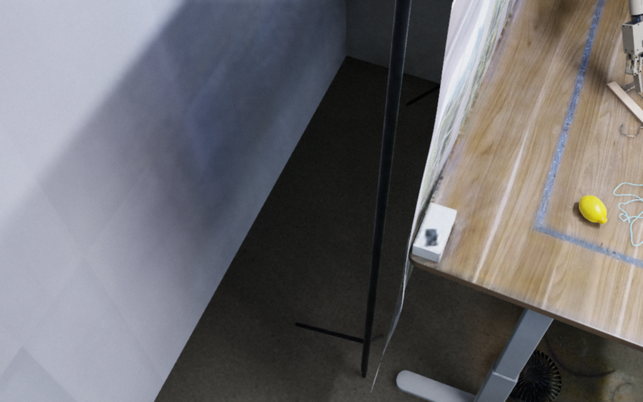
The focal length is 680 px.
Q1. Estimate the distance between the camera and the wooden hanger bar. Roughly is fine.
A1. 197 cm

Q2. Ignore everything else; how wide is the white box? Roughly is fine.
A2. 7 cm

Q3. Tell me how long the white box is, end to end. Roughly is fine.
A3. 15 cm

